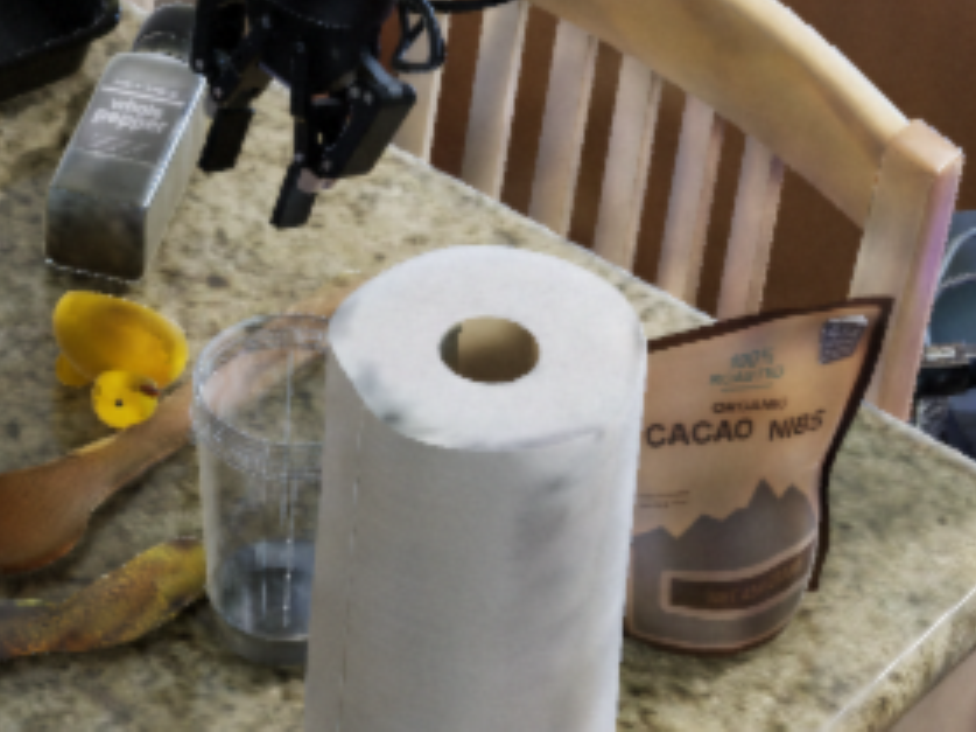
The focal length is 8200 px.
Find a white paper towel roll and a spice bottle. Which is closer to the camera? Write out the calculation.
White paper towel roll: at (404, 625), depth ≈ 385.6 cm
Spice bottle: at (131, 155), depth ≈ 427.0 cm
Comparison: 385.6 < 427.0
Answer: white paper towel roll
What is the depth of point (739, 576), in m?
4.064
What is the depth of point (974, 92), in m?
5.317
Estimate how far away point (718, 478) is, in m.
4.038
